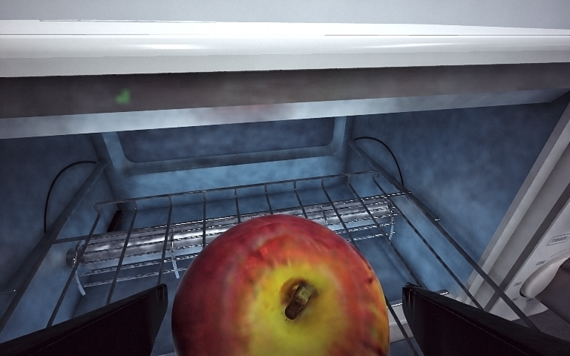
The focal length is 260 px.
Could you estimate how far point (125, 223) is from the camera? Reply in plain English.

27.2 cm from the camera.

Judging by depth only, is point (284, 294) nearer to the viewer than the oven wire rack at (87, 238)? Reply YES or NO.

YES.

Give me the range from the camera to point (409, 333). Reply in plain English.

I'd estimate 17.0 cm.

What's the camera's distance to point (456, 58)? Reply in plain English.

I'd say 7.2 cm.

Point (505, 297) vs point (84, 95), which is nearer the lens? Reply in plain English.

Point (84, 95) is nearer the lens.

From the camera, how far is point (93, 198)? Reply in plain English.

Looks like 23.6 cm.

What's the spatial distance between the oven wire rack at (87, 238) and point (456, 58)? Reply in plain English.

Somewhere around 20.1 cm.

